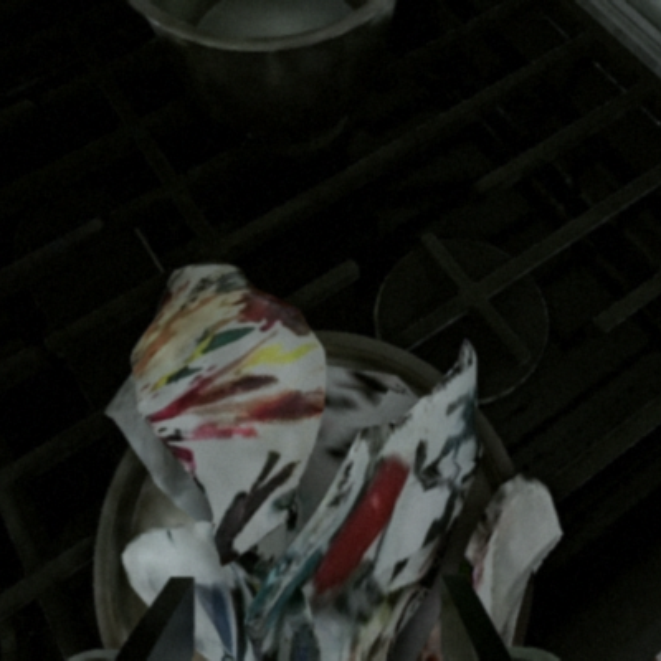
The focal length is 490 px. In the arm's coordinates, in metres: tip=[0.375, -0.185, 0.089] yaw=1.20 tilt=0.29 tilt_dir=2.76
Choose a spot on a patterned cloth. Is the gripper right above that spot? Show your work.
Patterned cloth: pixel (395, 498)
Spot straight below the gripper: (321, 591)
Offset right in the image ≈ 0.024 m
Offset up in the image ≈ 0.029 m
Image right, in the arm's axes = (cos(yaw), sin(yaw)) = (cos(1.20), sin(1.20)) = (0.362, 0.932)
Image up, in the arm's axes = (-sin(yaw), cos(yaw)) = (-0.932, 0.362)
Move = offset right * image right + offset up * image up = 0.024 * (0.362, 0.932) + 0.029 * (-0.932, 0.362) = (-0.018, 0.033) m
Goal = tip + move = (0.375, -0.185) + (-0.018, 0.033) = (0.357, -0.152) m
Distance to move = sqrt((-0.018)^2 + 0.033^2) = 0.038 m
Lined up (within 0.02 m)? 0.038 >= 0.02, so no
